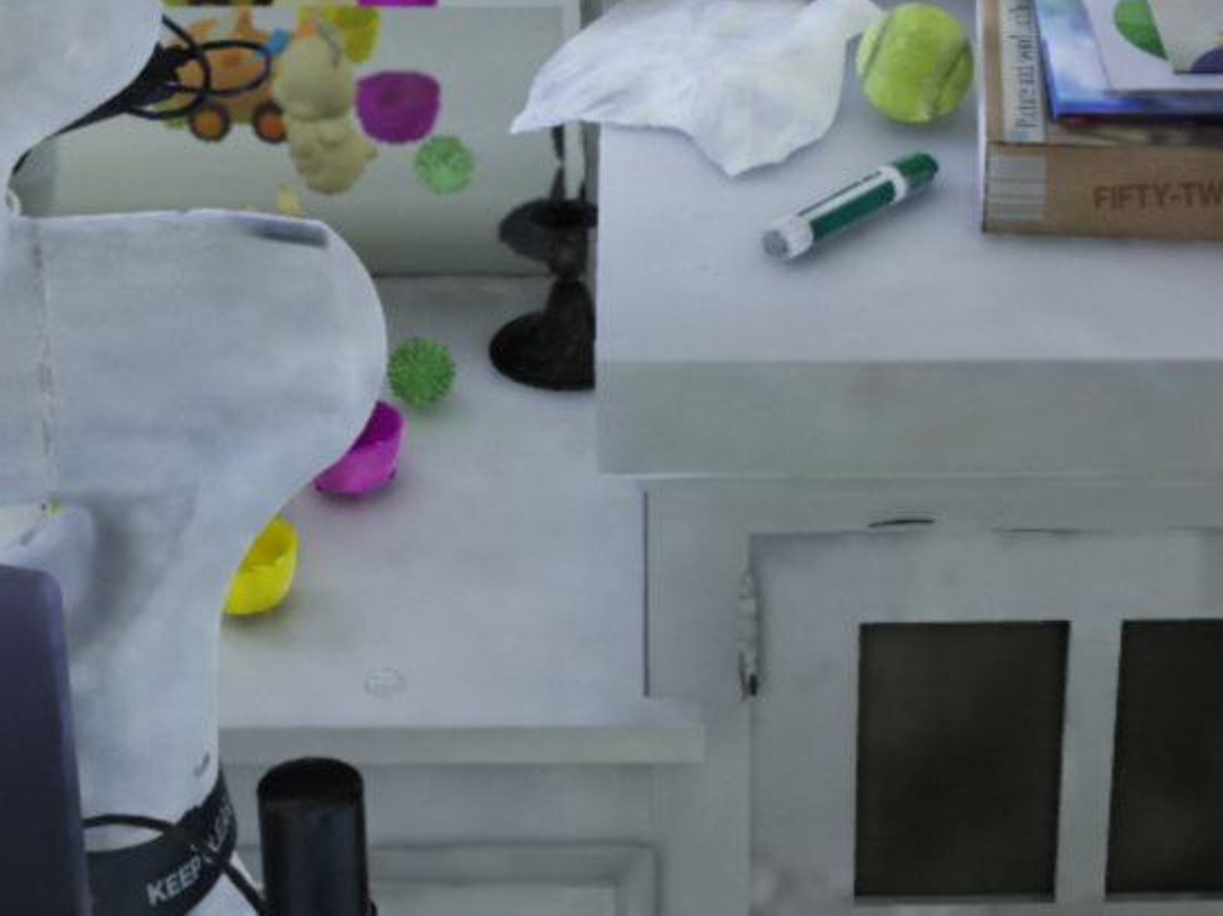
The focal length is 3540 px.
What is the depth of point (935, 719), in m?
1.816
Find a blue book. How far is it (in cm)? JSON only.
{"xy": [1070, 96], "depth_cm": 178.2}
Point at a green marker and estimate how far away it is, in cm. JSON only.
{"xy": [832, 218], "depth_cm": 176.1}
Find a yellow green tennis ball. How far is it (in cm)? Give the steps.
Position in the image: (935, 74)
Edges: (874, 21), (956, 104)
Span in pixels = sqrt((956 - 874)**2 + (104 - 21)**2) = 117 px
True span ~ 6.2 cm
Distance from the camera = focal length * true span / span in pixels = 3540 * 6.2 / 117 = 187.6 cm
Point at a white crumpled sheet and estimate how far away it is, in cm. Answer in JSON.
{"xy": [654, 45], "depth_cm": 191.8}
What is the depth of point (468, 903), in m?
1.843
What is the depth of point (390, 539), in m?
1.921
